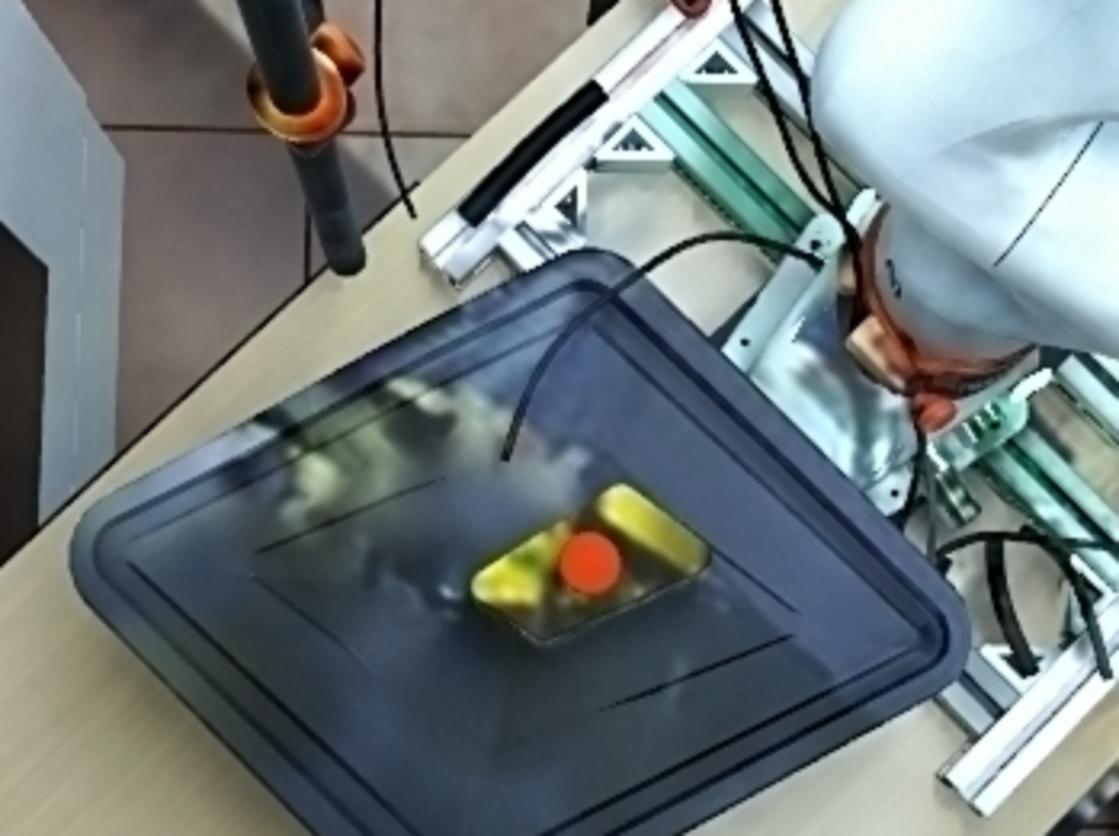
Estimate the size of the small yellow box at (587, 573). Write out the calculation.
True size ≈ 10.2 cm
Endpoints: (507, 625), (672, 520)
Apparent size = sqrt((672 - 507)^2 + (625 - 520)^2) = 196 px
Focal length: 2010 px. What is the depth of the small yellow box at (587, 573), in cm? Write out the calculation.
Depth = focal length * true size / apparent size = 2010 * 10.2 / 196 = 104.6 cm
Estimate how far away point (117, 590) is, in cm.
108.0
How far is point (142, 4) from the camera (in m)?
2.045
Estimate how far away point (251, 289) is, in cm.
201.8
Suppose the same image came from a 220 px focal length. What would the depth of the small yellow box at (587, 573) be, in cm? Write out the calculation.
Depth = focal length * true size / apparent size = 220 * 10.2 / 196 = 11.4 cm
